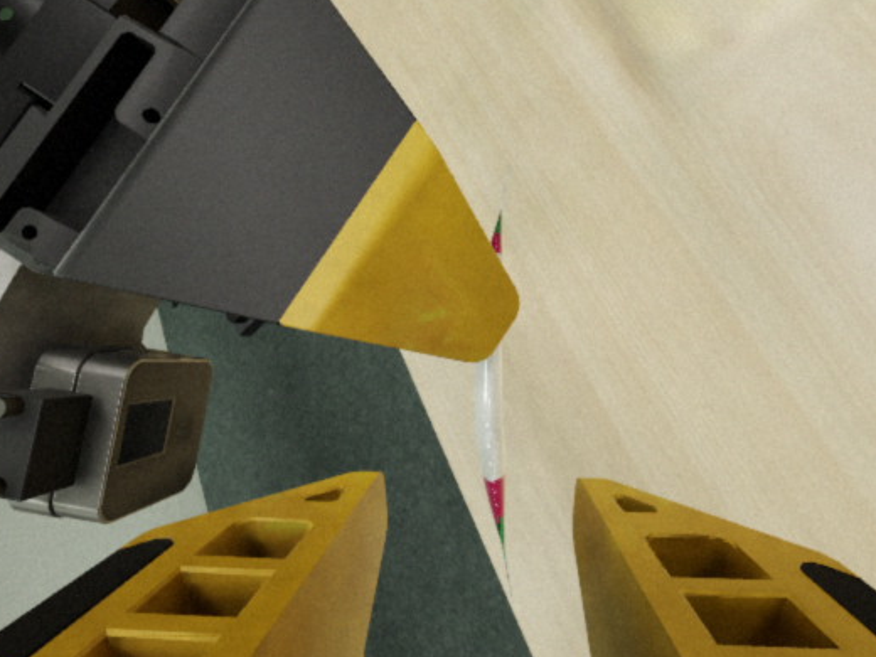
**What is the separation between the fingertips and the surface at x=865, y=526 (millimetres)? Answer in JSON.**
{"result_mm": 216}

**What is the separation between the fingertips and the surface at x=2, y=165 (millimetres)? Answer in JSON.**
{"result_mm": 95}

